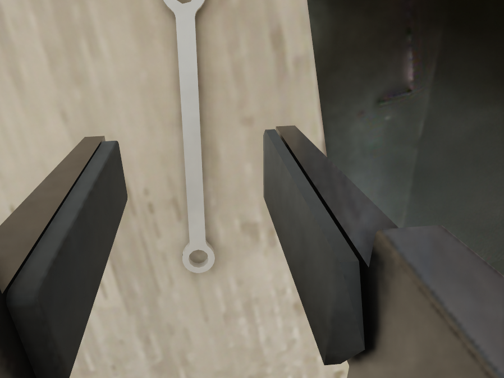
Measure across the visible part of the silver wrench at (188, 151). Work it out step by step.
True size ≈ 11.4 cm
Opposite edges: (184, 3), (192, 271)
Size in the image = √((192 − 184)² + (271 − 3)²) = 268 px
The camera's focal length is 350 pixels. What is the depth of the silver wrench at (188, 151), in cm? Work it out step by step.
Depth = focal length × true size / size in the image = 350 × 11.4 / 268 = 14.9 cm
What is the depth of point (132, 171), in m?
0.15
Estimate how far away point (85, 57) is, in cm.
13.7
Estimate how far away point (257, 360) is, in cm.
18.0
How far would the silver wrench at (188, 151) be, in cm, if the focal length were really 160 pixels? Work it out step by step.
Depth = focal length × true size / size in the image = 160 × 11.4 / 268 = 6.8 cm
